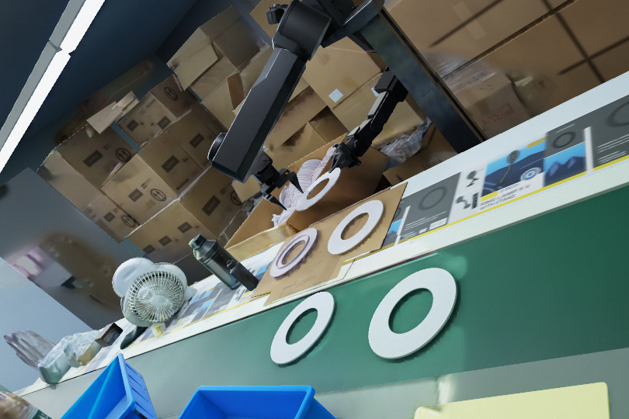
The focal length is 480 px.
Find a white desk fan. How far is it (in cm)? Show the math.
Location: (160, 299)
Endpoints: (120, 266), (175, 313)
Apparent size = √((175 − 120)² + (313 − 266)²) = 72 px
Actual size ≈ 27.7 cm
Depth = focal length × actual size / apparent size = 480 × 27.7 / 72 = 184.7 cm
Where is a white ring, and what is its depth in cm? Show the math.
Location: (446, 282)
Endpoints: (374, 352), (451, 274)
Apparent size = √((451 − 374)² + (352 − 274)²) = 110 px
Actual size ≈ 19.6 cm
Depth = focal length × actual size / apparent size = 480 × 19.6 / 110 = 85.5 cm
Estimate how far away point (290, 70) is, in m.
1.173
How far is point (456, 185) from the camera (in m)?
1.116
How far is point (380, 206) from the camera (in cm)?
129.2
